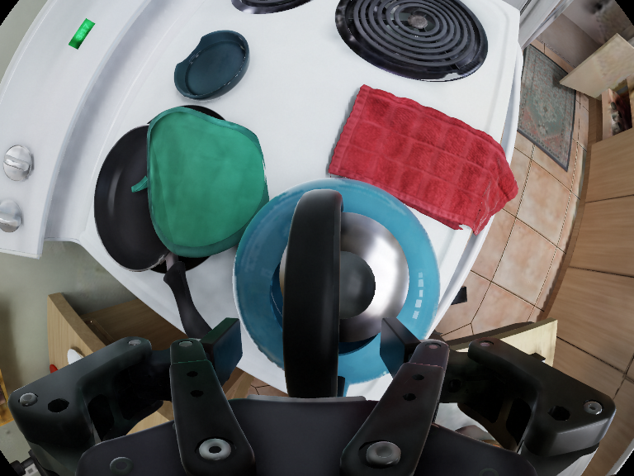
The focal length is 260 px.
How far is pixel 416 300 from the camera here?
0.185 metres

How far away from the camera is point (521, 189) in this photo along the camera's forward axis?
1.079 meters

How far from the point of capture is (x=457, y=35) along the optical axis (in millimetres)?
269

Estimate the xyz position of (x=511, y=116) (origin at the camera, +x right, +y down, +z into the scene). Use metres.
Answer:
(0.330, -0.205, 0.327)

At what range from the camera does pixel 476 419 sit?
62mm

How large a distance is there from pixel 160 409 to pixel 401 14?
0.825 metres

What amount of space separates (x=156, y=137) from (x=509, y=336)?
726mm

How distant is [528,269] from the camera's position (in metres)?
1.076

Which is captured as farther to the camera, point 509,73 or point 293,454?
point 509,73

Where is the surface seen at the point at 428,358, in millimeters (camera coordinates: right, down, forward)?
(34, 36, 69)

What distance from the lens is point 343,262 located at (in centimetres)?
14.9

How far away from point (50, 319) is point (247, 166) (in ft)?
2.194

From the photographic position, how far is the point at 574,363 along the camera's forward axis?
65.1 cm

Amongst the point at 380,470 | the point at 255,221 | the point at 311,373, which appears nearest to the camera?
the point at 380,470

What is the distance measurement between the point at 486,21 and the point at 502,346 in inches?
19.57

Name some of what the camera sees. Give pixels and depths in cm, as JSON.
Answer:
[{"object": "red towel", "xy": [407, 138], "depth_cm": 28.6}, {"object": "stove knob", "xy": [27, 168], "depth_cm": 18.6}]

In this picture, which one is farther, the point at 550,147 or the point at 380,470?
the point at 550,147

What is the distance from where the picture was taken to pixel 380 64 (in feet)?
0.958
